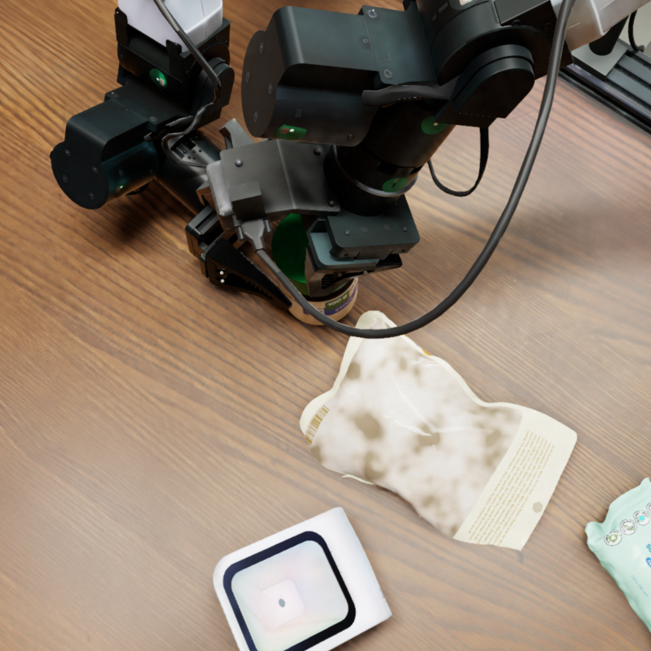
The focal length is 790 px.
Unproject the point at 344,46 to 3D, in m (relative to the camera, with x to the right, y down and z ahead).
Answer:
(0.010, -0.143, 0.411)

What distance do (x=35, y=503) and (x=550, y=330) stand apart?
0.46m

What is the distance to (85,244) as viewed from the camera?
28.53 inches

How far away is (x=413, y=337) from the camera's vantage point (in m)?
0.69

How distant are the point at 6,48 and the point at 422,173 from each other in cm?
43.0

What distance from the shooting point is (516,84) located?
0.39 m

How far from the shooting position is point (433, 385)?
64.4 cm

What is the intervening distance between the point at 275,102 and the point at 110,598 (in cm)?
41.5

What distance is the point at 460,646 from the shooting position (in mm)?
602

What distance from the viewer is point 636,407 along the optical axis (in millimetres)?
667

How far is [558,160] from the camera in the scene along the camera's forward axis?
2.465 feet

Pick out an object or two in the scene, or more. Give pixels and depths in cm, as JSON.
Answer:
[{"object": "white rounded box", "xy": [266, 601], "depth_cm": 57.5}]

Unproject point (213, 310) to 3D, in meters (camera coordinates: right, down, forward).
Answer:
(-0.099, -0.013, 0.701)

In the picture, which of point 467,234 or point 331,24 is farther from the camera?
point 467,234

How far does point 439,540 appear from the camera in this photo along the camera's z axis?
2.068 ft

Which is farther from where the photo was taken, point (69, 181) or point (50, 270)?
point (50, 270)

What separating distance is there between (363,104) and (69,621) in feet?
1.49

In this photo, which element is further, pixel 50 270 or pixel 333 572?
pixel 50 270
